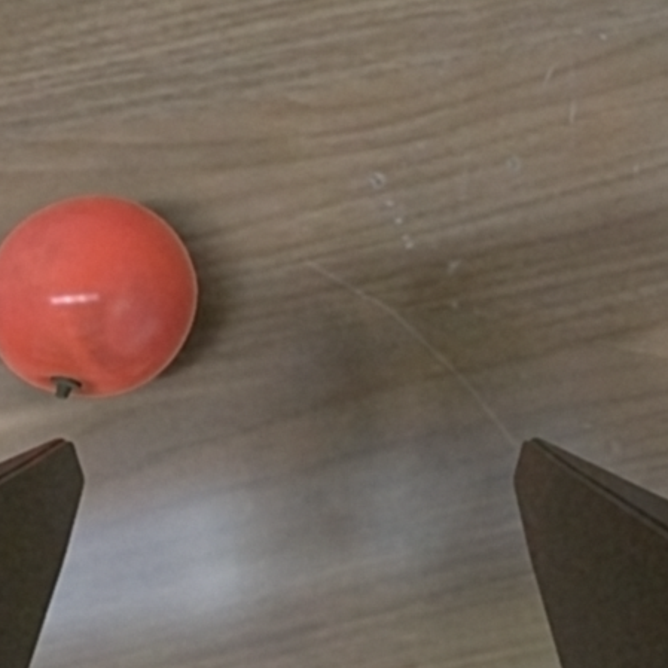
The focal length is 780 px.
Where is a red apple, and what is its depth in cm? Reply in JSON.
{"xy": [88, 259], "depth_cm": 19.8}
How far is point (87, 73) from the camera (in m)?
0.270
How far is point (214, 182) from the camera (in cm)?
26.1
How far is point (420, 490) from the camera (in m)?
0.239
